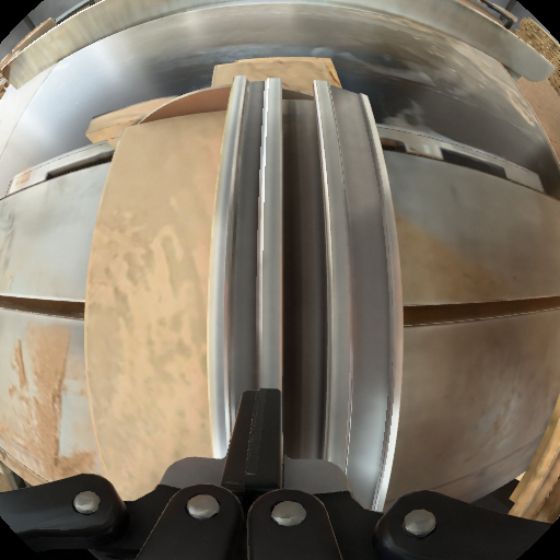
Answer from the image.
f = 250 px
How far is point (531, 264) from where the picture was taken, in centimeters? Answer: 17.2
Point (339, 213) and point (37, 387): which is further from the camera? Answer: point (37, 387)
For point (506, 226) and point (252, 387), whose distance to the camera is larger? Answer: point (506, 226)
